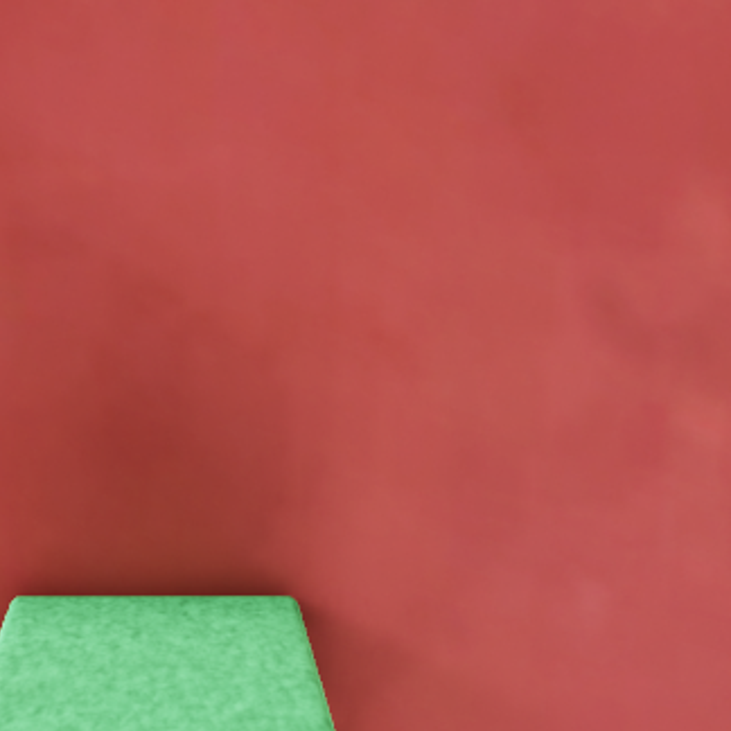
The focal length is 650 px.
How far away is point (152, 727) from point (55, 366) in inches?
2.35

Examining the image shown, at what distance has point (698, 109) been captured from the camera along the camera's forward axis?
0.125 m

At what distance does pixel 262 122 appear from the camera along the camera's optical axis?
0.104 m

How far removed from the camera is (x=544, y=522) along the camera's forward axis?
14.1cm

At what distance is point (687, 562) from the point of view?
0.153 metres

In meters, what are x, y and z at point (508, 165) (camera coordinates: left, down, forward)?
(-0.020, -0.033, 0.118)

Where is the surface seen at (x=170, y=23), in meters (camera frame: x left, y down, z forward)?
(0.031, -0.053, 0.095)

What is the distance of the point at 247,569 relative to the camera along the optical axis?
0.126m

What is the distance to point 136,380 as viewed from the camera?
0.359 ft

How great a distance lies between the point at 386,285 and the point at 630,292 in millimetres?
42

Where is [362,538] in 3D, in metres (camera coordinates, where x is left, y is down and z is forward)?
(0.004, 0.033, 0.131)

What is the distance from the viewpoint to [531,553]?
0.143 metres

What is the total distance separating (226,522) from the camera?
122 mm

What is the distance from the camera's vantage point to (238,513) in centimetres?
12.2

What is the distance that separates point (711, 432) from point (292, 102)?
0.322 feet
